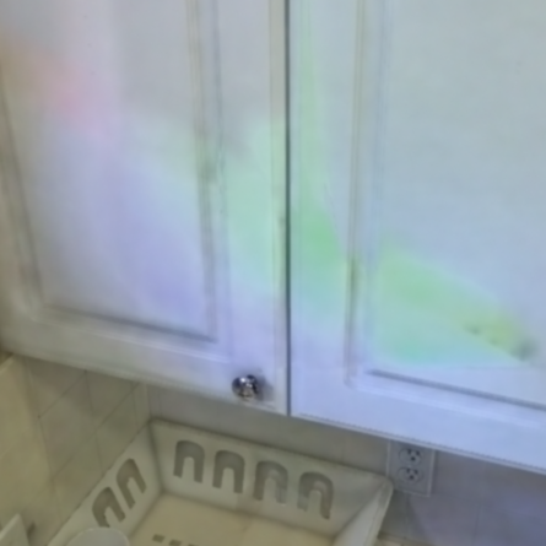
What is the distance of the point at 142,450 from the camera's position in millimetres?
1361

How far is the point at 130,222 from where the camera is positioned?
2.648ft

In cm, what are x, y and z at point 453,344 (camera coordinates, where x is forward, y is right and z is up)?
(73.2, 16.9, -6.7)

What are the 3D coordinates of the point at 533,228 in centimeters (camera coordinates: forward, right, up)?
(65.4, 21.7, 3.6)

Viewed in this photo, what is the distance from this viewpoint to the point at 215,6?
67.1 centimetres

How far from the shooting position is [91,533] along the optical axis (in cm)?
118.3

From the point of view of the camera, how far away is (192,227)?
78.2cm

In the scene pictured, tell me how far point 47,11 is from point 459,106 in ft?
1.25

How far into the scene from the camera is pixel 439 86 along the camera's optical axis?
63.0 cm

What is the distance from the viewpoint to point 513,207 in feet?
2.14

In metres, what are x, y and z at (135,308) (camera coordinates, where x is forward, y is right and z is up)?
(0.859, -0.148, -0.039)

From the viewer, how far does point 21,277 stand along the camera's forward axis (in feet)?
2.96

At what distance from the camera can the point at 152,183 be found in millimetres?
775
